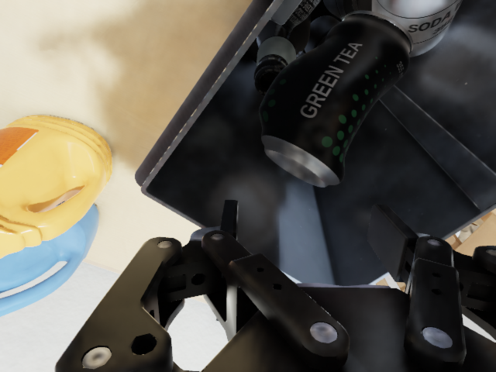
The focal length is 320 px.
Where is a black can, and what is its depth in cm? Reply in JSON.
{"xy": [344, 72], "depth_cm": 18.8}
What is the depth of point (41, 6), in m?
0.428
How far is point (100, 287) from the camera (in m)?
0.711
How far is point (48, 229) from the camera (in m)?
0.399
